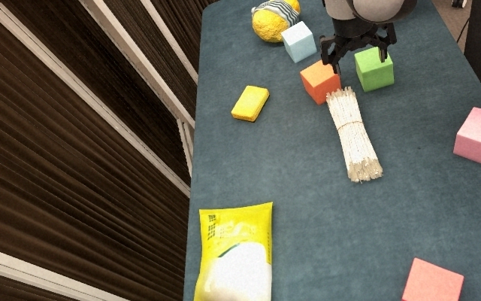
Can you tell how far the light blue cube @ (300, 35) is from the camera?
Options: 11 inches | 25 inches | 38 inches | 16 inches
38 inches
How far away does the green cube @ (373, 71) sit from the point where this was shot?
Options: 32 inches | 18 inches | 10 inches | 59 inches
32 inches
Is the yellow white bag @ (231, 255) or is the yellow sponge @ (244, 107) the farther one from the camera?
Options: the yellow sponge | the yellow white bag
the yellow sponge
length the yellow sponge @ (244, 107) please
Options: 4 inches | 14 inches | 6 inches | 9 inches
4 inches
